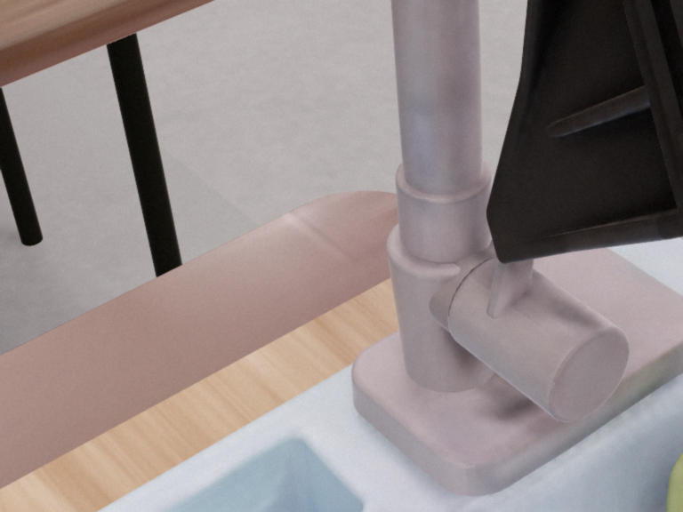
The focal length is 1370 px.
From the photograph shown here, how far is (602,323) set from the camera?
295 millimetres

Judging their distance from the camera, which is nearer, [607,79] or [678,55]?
[678,55]

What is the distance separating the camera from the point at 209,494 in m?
0.34

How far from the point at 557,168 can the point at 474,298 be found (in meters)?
0.05

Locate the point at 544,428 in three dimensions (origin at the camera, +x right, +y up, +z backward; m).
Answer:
(0.049, -0.041, -0.328)

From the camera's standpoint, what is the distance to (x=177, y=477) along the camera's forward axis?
34.1 centimetres

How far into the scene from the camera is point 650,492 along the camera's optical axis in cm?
35.6

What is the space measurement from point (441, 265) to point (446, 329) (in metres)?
0.02

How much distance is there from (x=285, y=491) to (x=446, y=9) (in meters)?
0.14

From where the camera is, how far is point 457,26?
0.28m

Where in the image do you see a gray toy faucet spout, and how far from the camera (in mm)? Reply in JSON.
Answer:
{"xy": [446, 70], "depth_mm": 287}

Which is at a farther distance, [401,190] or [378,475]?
[378,475]

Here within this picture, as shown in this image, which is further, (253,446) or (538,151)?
(253,446)

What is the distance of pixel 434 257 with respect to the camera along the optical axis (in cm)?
31.6

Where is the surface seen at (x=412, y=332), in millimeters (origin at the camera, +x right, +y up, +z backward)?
(17, -18, -331)

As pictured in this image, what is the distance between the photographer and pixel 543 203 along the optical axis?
27.5 cm

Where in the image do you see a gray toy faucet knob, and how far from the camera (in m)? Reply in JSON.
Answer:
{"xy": [564, 352], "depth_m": 0.290}

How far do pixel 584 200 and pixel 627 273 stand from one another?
0.366 feet

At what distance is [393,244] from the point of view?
0.32m
